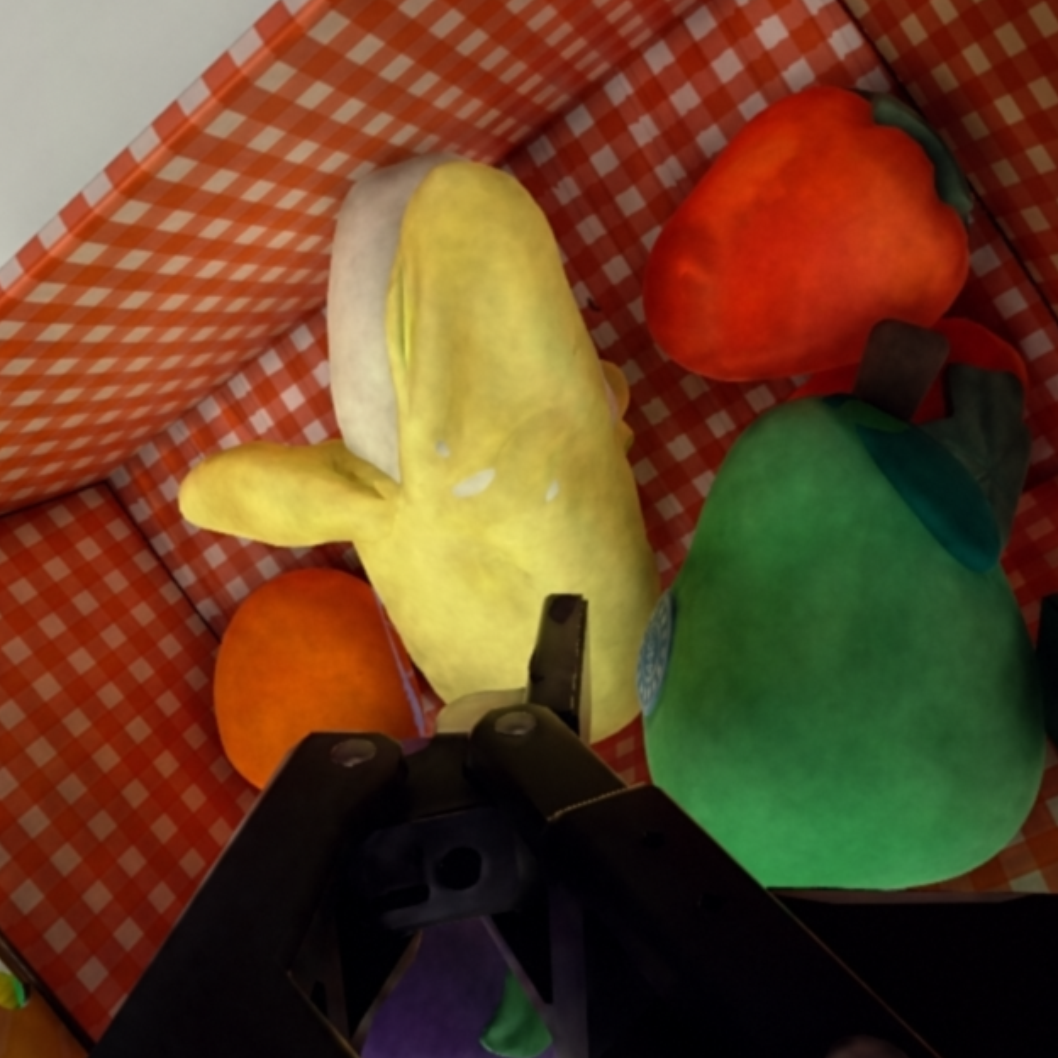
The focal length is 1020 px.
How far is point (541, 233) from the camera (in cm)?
15.5
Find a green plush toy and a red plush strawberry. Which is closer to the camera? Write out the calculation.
Green plush toy: pixel (826, 623), depth ≈ 14.4 cm
Red plush strawberry: pixel (757, 256), depth ≈ 17.2 cm
Comparison: 14.4 < 17.2
Closer to the camera: green plush toy
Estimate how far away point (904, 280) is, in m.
0.171
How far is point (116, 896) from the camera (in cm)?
22.0
